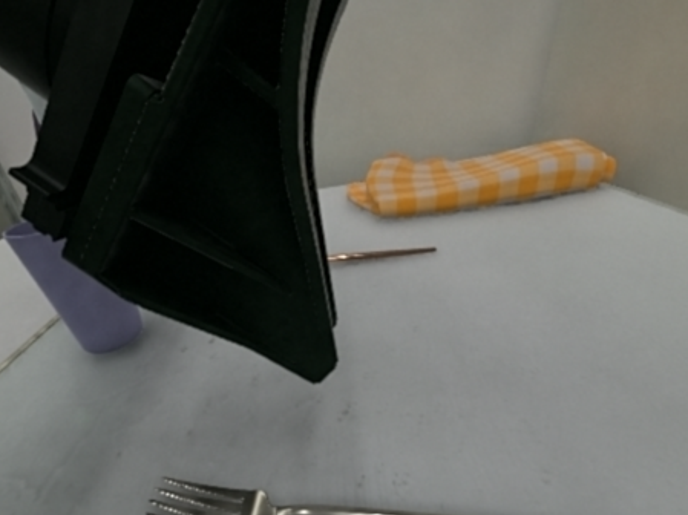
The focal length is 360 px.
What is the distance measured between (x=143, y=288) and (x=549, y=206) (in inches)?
21.98

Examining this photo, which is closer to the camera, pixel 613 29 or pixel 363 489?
pixel 363 489

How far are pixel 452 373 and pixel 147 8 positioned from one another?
25.1 cm

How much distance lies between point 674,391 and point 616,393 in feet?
0.093

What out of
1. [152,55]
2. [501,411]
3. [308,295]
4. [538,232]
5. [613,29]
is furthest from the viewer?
[613,29]

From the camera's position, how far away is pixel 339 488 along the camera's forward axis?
0.175m

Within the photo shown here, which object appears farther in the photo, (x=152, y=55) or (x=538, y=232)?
(x=538, y=232)

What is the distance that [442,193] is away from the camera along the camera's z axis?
55.5cm

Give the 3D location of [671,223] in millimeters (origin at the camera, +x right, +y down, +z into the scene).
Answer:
(317, -21, 473)

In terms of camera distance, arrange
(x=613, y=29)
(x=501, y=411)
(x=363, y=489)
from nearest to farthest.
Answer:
(x=363, y=489) < (x=501, y=411) < (x=613, y=29)

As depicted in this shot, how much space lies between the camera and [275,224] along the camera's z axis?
9.9 cm

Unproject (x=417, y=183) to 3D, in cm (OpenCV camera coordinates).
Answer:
(9.2, -10.1, 62.4)

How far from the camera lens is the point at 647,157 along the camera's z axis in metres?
0.607

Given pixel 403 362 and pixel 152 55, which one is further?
pixel 403 362

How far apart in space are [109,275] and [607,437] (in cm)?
25.2

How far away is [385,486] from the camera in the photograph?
17.7cm

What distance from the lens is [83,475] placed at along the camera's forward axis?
0.170 m

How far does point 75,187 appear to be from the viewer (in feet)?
0.273

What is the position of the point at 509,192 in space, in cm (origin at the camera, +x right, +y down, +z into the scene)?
(19.7, -7.2, 56.2)

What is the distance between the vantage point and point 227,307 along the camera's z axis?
0.344 feet

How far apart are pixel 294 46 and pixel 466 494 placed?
0.199 m

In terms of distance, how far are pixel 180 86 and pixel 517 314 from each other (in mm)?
311

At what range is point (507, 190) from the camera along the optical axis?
22.11 inches
